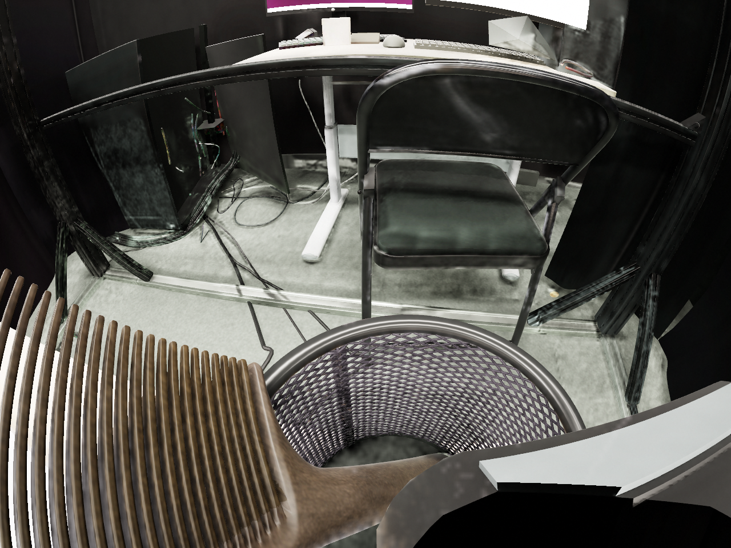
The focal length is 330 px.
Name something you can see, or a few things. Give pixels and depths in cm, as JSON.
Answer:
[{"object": "folding chair", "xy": [469, 196], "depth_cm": 74.8}, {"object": "dark brown comb", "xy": [140, 484], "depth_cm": 3.3}, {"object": "black wire mesh cup", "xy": [372, 443], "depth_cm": 15.4}]

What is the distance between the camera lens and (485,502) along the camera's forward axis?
0.017 metres

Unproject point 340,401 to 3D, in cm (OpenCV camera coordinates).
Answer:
(-0.9, 4.5, 11.0)

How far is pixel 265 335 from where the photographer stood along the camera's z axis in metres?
0.980

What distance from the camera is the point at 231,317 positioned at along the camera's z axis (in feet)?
3.385

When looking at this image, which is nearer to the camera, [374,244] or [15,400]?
[15,400]

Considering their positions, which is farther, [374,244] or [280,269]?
[280,269]

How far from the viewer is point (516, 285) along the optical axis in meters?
1.113

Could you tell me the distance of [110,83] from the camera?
82.0 centimetres

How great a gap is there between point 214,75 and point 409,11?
29.89 inches

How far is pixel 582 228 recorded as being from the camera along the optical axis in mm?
855

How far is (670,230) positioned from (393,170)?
0.775 metres

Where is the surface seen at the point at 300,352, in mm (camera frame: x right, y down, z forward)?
(-17, 20, 84)

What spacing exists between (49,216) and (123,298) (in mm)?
583

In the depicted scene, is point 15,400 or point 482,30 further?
point 482,30

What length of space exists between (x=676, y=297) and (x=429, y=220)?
0.887 metres

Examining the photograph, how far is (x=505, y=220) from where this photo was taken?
0.682 metres

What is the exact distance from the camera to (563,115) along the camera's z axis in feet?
1.334
